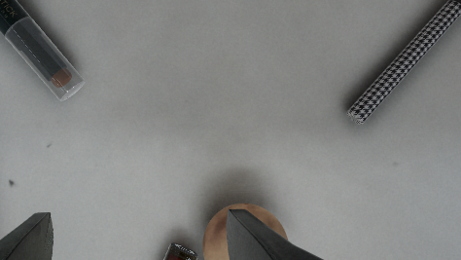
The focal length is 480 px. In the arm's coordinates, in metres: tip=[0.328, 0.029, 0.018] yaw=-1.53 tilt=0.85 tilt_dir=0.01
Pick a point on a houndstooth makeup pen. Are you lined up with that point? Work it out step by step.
Houndstooth makeup pen: at (437, 22)
Where the gripper would land if lowered vertically: (137, 185)
Error right in the image ≈ 0.160 m
Error up in the image ≈ 0.080 m
Image right, in the arm's axes = (cos(yaw), sin(yaw)) = (cos(-1.53), sin(-1.53)) = (0.041, -0.999)
Image up, in the arm's axes = (-sin(yaw), cos(yaw)) = (0.999, 0.041)
Move = error right * image right + error up * image up = 0.160 * (0.041, -0.999) + 0.080 * (0.999, 0.041) = (0.086, -0.157) m
Target = tip + move = (0.328, 0.029) + (0.086, -0.157) = (0.414, -0.128) m
Distance to move = sqrt(0.086^2 + (-0.157)^2) = 0.179 m
Lined up (within 0.02 m)? 0.179 >= 0.02, so no
